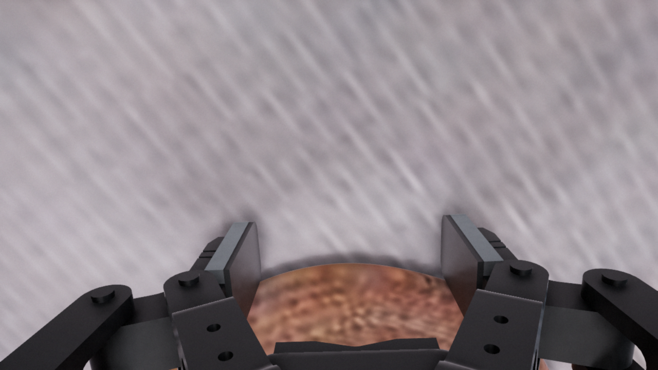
distance camera to point [73, 356] ... 8.6 centimetres
point [507, 261] rearward offset from point [293, 355] ... 2.9 centimetres
farther object (point [440, 284] | point [493, 306]) ... Point [440, 284]
point [600, 344] depth from viewpoint ... 10.0 centimetres
distance from camera to point [232, 321] ... 8.4 centimetres
distance between point [73, 356] and point [600, 344] ... 10.9 centimetres
point [293, 355]–point [507, 261] distance ... 5.9 centimetres
